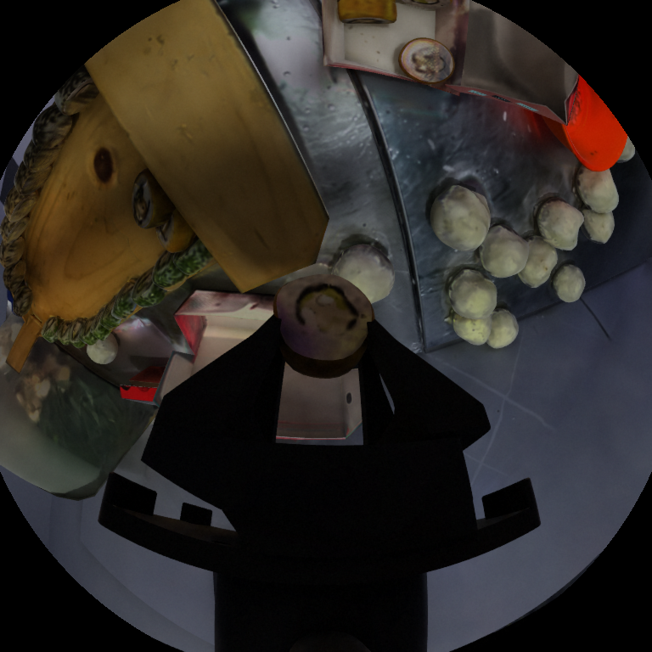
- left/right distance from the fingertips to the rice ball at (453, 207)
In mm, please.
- 120 mm to the right
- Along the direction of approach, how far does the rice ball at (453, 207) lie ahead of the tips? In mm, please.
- 123 mm
